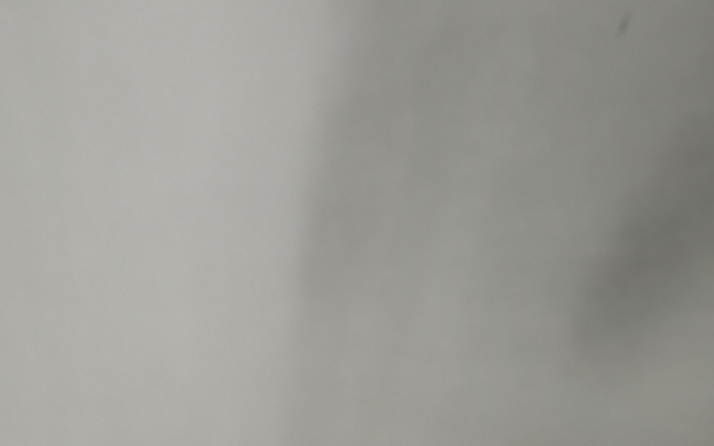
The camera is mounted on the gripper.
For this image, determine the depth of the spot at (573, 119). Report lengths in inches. About 6.3 in.
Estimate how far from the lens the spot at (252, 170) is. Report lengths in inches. Roughly 6.9 in from the viewpoint.
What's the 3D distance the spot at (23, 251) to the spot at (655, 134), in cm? That's roughly 17.2 cm.
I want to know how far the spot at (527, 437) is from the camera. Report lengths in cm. Estimated at 22.7 cm.
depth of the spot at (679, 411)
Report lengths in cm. Roughly 21.2 cm.
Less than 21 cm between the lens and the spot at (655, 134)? Yes
